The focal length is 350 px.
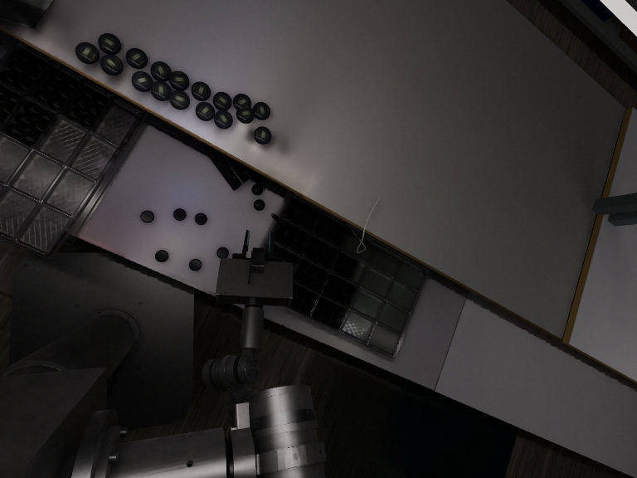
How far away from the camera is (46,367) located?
0.626 meters

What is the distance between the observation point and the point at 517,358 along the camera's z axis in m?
1.265

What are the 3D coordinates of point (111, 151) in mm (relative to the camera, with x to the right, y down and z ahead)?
(-507, -214, 866)

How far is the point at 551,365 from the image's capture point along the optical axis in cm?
131.7

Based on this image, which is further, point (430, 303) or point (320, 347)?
point (320, 347)

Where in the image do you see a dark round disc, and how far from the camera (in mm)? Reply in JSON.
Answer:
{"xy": [81, 50], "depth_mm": 537}

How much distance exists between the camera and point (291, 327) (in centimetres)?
99.9

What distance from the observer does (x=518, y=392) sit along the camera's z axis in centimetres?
125.7

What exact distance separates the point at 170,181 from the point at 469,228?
74.0cm

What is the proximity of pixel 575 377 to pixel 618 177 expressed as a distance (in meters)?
0.826

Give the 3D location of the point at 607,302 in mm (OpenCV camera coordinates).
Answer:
(732, 161, 896)

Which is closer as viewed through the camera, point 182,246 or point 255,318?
point 255,318

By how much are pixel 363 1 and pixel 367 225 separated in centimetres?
46.0

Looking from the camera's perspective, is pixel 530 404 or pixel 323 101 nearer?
pixel 323 101

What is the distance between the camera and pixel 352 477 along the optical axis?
1.878 metres

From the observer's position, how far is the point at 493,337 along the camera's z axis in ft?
4.050

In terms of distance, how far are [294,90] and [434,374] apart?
3.150 ft

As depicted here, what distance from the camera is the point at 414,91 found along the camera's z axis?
75.3cm
